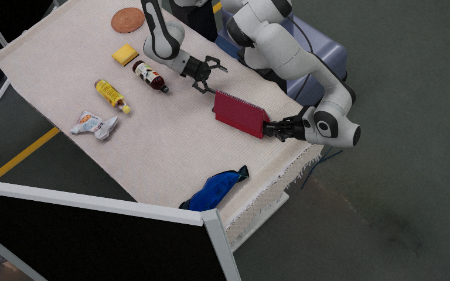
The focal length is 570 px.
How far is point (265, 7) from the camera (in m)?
1.713
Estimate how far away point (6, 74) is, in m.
2.499
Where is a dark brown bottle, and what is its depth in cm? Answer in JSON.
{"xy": [146, 77], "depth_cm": 231.8}
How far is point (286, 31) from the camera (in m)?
1.704
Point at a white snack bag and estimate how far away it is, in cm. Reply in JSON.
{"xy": [87, 122], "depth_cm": 227.1}
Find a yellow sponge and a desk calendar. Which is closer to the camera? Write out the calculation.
Yellow sponge: at (123, 58), depth ≈ 242.2 cm
Desk calendar: at (246, 118), depth ≈ 210.6 cm
Compare the depths: 210.6 < 242.2
Closer: desk calendar
